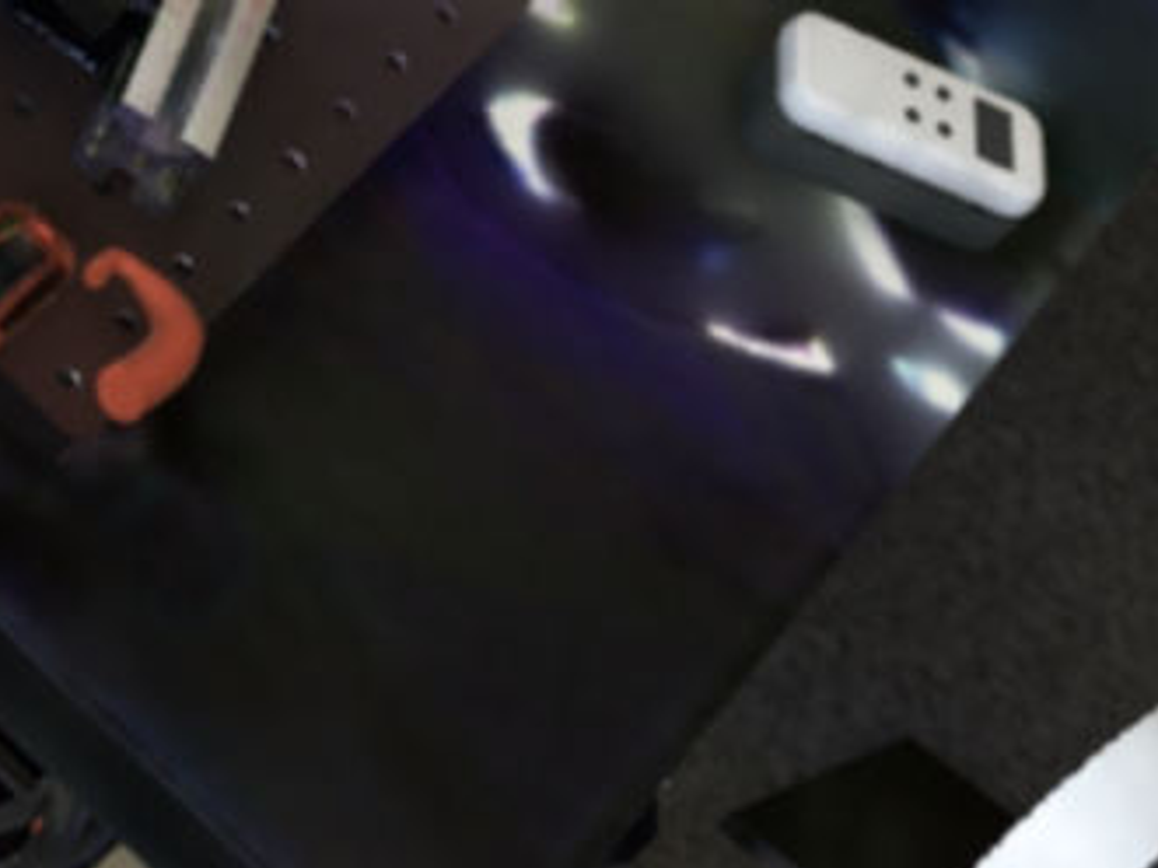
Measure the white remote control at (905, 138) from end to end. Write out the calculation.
Physical size ≈ 8.4 cm
Edge pixels: (743, 66), (1041, 199)
Size in pixels = √((1041 - 743)² + (199 - 66)²) = 326 px
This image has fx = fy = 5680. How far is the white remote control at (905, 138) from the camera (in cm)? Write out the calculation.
Depth = focal length × physical size / size in pixels = 5680 × 8.4 / 326 = 146.4 cm
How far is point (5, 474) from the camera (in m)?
1.24
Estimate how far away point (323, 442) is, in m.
1.30
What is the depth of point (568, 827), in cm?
129.2
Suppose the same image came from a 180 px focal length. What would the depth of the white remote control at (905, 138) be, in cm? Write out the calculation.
Depth = focal length × physical size / size in pixels = 180 × 8.4 / 326 = 4.6 cm
